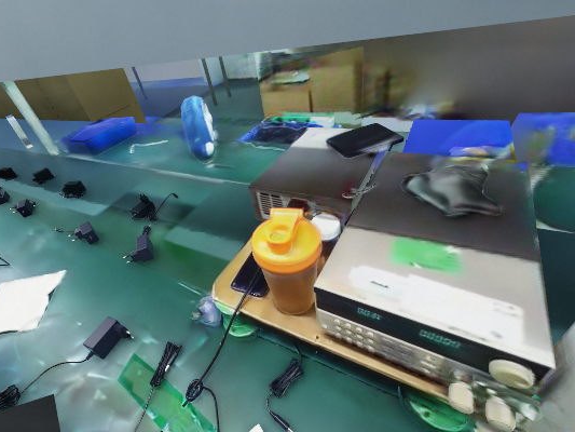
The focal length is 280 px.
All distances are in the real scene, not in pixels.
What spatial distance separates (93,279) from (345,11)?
766 mm

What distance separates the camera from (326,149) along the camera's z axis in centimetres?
66.3

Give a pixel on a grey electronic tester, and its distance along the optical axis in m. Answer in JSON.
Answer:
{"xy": [443, 307], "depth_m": 0.314}

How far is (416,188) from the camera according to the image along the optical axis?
0.471 meters

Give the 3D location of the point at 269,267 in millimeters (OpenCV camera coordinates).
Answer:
(-25, 67, 368)

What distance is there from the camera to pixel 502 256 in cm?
35.7

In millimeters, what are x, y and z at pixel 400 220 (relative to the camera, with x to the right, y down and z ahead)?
(163, 7, 428)

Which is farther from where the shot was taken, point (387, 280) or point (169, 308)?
point (169, 308)

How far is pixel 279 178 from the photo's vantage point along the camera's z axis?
1.919ft

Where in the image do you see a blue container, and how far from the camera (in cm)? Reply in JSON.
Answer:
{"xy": [89, 143], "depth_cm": 128.0}

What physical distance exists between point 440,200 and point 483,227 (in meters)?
0.066

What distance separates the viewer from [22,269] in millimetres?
733

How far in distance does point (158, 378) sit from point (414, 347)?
398mm

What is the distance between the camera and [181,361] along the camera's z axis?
48.6 centimetres

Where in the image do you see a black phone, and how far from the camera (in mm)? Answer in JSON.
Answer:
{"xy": [350, 142], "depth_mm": 655}

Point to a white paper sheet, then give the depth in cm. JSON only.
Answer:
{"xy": [1, 312], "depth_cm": 61.3}

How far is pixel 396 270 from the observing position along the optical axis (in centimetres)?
35.9

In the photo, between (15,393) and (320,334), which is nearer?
(320,334)

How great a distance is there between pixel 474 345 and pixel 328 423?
23.3 cm

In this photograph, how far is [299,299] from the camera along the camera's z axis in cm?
42.3

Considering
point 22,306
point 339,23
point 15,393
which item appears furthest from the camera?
point 22,306
